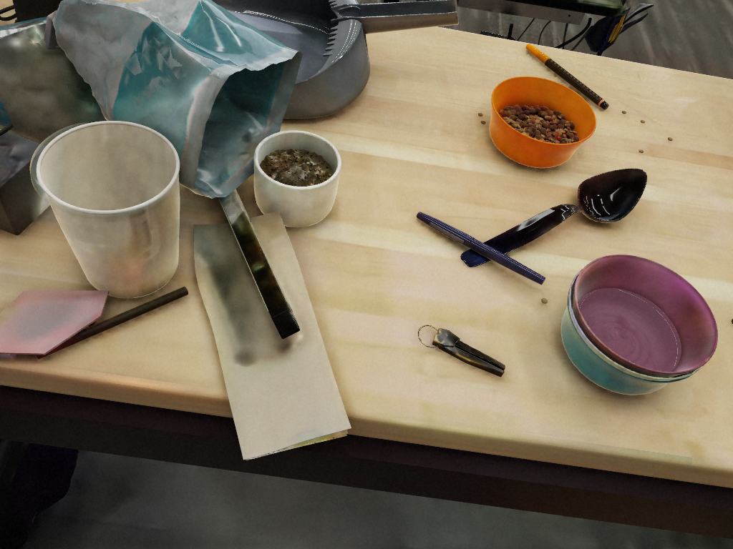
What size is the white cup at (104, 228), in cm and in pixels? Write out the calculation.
Real size ≈ 13.4 cm
Edges: (104, 120), (104, 290)
Apparent size = 290 - 120 = 170 px
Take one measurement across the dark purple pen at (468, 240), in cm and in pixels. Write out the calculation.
Real size ≈ 14.0 cm
Edges: (417, 214), (544, 281)
Apparent size = sqrt((544 - 417)^2 + (281 - 214)^2) = 144 px
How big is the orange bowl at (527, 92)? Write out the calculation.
Real size ≈ 11.7 cm
Edges: (490, 119), (596, 125)
Apparent size = sqrt((596 - 490)^2 + (125 - 119)^2) = 106 px
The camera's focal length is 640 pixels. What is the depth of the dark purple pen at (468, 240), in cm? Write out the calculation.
Depth = focal length * real size / apparent size = 640 * 14.0 / 144 = 62.2 cm
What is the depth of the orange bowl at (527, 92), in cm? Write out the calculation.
Depth = focal length * real size / apparent size = 640 * 11.7 / 106 = 70.6 cm
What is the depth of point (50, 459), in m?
1.308
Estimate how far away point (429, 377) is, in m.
0.529
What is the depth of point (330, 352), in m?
0.530
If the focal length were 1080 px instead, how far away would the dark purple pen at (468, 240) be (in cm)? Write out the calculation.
Depth = focal length * real size / apparent size = 1080 * 14.0 / 144 = 105.0 cm
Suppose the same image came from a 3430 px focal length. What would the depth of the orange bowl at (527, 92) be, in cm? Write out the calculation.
Depth = focal length * real size / apparent size = 3430 * 11.7 / 106 = 378.6 cm
